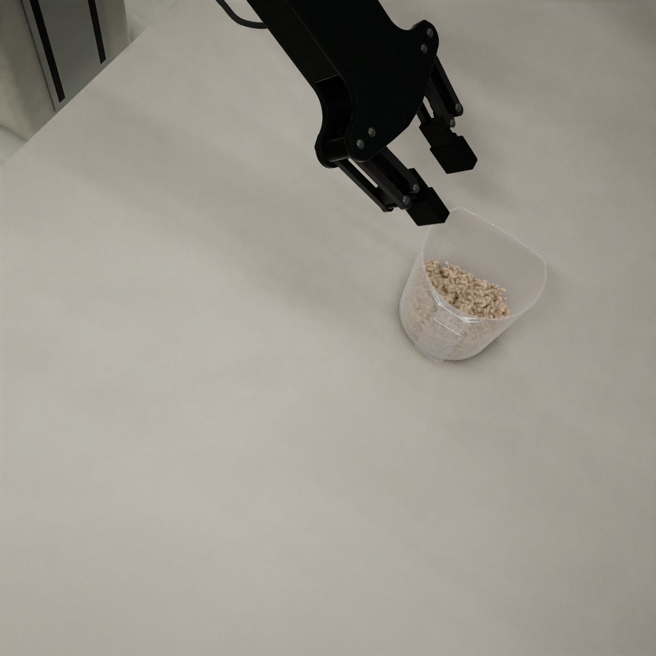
dist the clear cup at (421, 316) to the spot at (591, 495) in centimetres?
=> 14.8
Determine the distance from the spot at (221, 503) to the spot at (393, 444). In centimetres, please.
=> 10.4
Give me the difference in range between the spot at (26, 131) and the spot at (626, 567), the first being farther. In centimetres, please.
=> 48.7
From the spot at (216, 530), how far is the spot at (26, 131) in centimetres?
=> 68.5
Who's farther from the camera here, the clear cup at (421, 316) or the spot at (306, 72)?
=> clear cup at (421, 316)
Work out how far the spot at (393, 444) is from the camera's viewpoint. In centimetres, please.
=> 45.9
Estimate the camera's range to the spot at (591, 495). In centimetres, please.
=> 46.3
